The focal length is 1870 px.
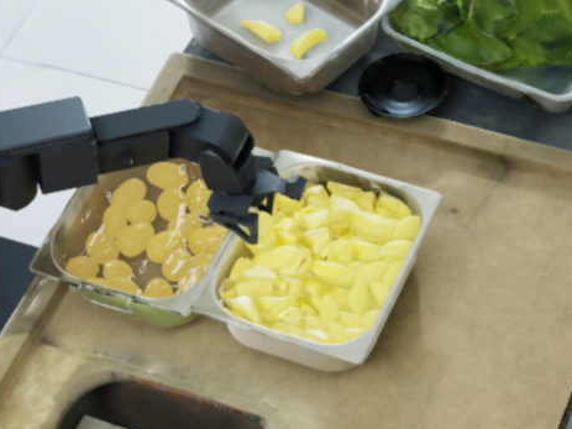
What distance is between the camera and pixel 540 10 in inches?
119.31

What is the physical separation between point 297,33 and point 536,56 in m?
0.402

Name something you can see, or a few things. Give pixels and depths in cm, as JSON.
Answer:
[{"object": "black bowl", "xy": [403, 88], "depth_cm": 302.4}, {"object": "potato wedge", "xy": [271, 256], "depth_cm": 273.5}]

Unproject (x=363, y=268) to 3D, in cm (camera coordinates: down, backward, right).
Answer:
(7.9, -271.3, 11.3)

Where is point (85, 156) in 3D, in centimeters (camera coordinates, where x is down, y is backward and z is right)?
(-7.8, -252.0, -26.9)

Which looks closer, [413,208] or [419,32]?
[413,208]

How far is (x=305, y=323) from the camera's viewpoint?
269.4 cm

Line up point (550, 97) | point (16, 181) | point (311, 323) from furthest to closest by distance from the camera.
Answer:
point (550, 97)
point (311, 323)
point (16, 181)

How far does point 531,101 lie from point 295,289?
0.549 meters

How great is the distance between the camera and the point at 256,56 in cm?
298.4

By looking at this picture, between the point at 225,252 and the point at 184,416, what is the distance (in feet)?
0.819

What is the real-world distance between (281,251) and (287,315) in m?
0.110

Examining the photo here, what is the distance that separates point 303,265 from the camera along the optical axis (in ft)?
8.961

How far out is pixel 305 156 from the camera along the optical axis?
284.0 centimetres

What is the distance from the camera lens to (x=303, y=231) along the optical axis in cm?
281.5

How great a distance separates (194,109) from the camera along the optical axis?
2571mm

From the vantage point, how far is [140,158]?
257.8cm

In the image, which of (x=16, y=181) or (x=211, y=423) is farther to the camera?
(x=211, y=423)
